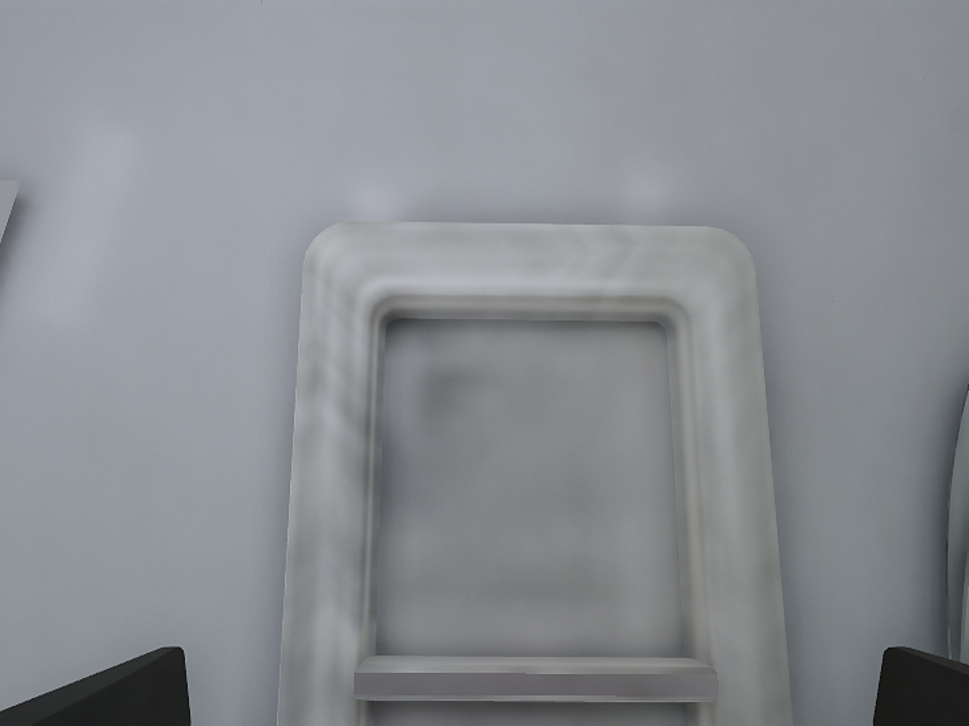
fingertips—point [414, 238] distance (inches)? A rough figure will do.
Roughly 3 in.
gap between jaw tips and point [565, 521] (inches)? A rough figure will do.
Roughly 1 in.
